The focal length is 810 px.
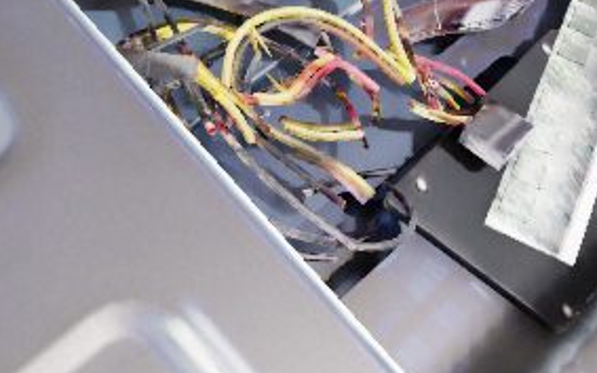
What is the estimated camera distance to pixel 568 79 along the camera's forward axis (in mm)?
297

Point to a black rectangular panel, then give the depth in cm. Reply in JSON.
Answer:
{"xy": [532, 281], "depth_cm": 27.0}

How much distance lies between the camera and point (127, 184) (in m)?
0.108

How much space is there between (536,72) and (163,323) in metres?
0.230

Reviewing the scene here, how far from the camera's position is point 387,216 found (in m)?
0.310

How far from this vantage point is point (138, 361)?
0.102 metres

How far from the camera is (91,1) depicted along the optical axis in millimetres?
307

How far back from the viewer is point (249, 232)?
0.353 feet

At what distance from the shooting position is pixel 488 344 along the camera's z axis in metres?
0.269

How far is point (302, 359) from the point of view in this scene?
0.337 ft

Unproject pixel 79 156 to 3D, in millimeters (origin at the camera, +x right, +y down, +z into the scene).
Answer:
(-30, -4, 109)

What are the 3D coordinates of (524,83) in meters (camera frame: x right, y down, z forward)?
(0.083, -0.038, 0.296)

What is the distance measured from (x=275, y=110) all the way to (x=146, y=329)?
204 mm
